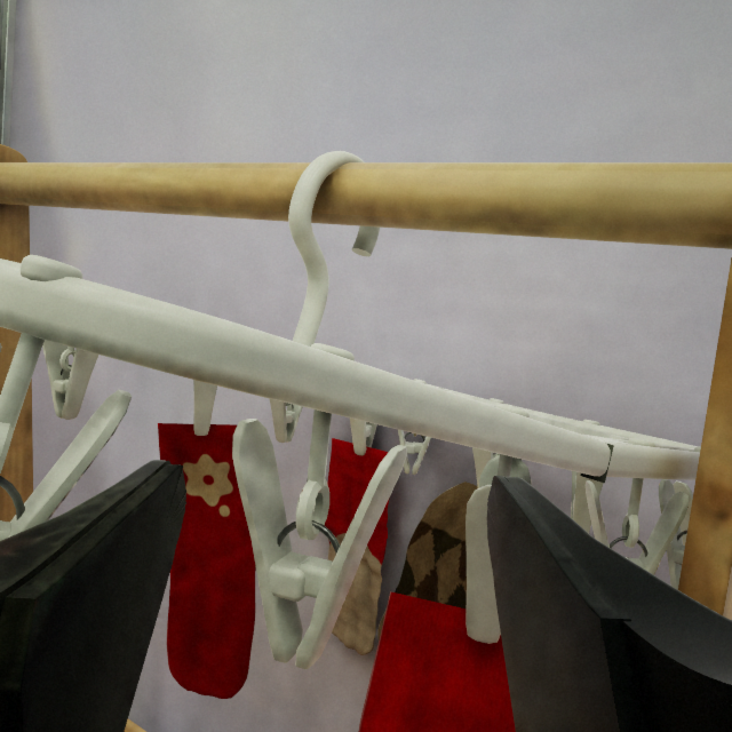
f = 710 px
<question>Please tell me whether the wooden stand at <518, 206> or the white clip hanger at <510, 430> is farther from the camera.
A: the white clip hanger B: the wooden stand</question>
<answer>B: the wooden stand</answer>
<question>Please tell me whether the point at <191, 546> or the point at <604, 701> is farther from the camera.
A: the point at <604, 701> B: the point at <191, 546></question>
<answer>B: the point at <191, 546></answer>
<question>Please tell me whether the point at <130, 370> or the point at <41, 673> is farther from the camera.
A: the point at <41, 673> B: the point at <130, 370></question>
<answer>B: the point at <130, 370></answer>
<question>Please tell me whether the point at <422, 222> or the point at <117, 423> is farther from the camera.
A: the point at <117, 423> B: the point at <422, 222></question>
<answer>B: the point at <422, 222></answer>
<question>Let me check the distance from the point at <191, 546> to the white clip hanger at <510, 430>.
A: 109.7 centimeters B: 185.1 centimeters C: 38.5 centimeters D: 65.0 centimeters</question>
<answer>C: 38.5 centimeters</answer>
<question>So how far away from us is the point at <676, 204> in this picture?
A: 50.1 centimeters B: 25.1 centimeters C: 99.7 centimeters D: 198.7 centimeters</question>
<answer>B: 25.1 centimeters</answer>
